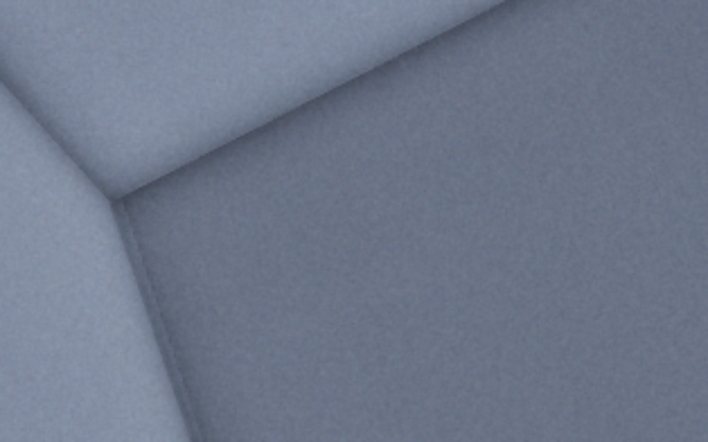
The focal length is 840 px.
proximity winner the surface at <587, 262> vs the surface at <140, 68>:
surface at <587, 262>
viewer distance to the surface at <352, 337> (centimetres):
27.2
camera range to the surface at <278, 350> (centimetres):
27.7
